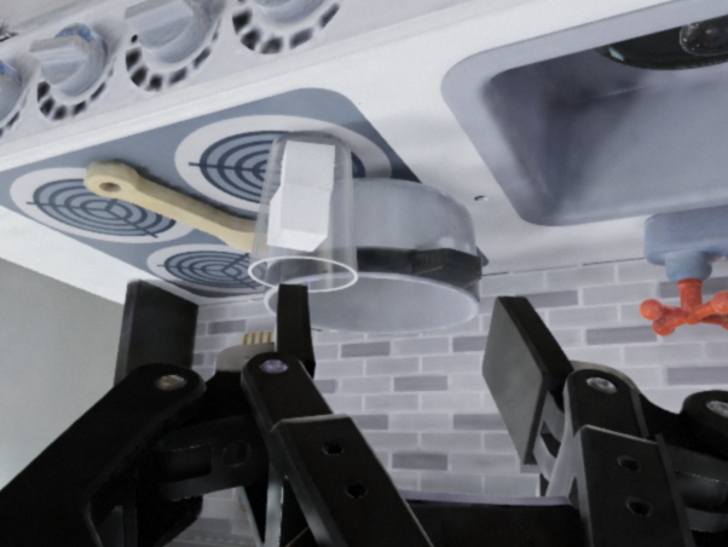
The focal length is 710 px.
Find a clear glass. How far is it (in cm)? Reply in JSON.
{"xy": [318, 212], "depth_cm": 32.5}
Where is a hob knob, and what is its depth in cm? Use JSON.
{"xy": [71, 67], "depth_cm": 39.1}
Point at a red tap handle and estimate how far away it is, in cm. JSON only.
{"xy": [666, 324], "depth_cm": 41.0}
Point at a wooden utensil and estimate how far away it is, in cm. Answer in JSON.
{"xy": [155, 196], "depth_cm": 40.9}
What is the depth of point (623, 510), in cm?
8.9
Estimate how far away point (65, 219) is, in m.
0.478
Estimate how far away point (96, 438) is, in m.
0.103
